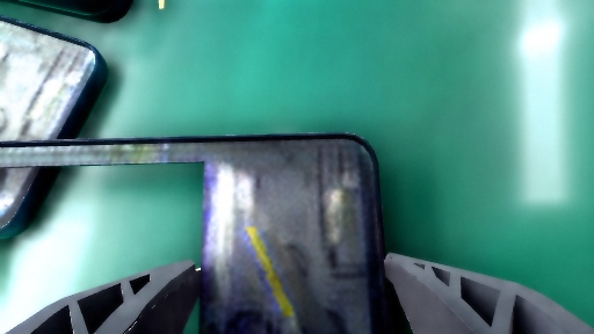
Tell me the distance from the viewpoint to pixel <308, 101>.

The depth is 16.6 centimetres.

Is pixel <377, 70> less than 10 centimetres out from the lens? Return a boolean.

False

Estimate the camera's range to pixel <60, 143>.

I'd say 13.2 centimetres.

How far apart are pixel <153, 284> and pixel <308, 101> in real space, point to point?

My estimate is 9.5 centimetres.

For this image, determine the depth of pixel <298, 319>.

I'd estimate 12.0 centimetres.

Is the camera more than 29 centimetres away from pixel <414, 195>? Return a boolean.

False

